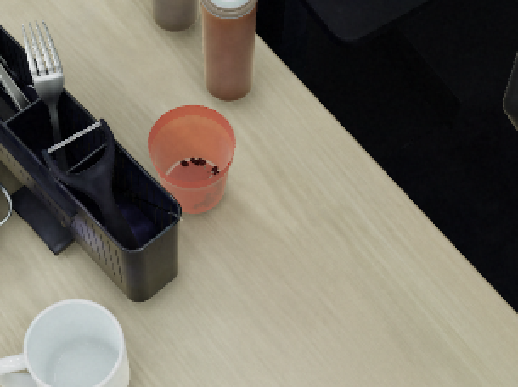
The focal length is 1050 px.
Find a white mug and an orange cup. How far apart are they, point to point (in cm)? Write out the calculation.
White mug: at (60, 336), depth ≈ 87.5 cm
Orange cup: at (179, 143), depth ≈ 94.8 cm
Difference in the image plane ≈ 19.5 cm
Depth difference = 94.8 − 87.5 = 7.3 cm
Total distance = √(difference in the image plane² + depth difference²) = √(19.5² + 7.3²) = 20.8 cm
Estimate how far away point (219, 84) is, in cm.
97.1
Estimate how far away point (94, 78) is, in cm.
101.5
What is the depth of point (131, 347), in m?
0.90
